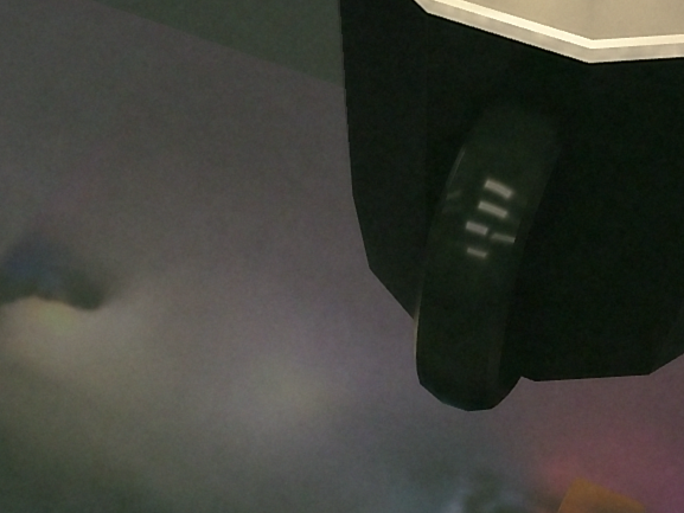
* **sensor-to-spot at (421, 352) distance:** 0.192 m
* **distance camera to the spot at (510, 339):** 0.230 m
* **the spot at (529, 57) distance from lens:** 0.186 m
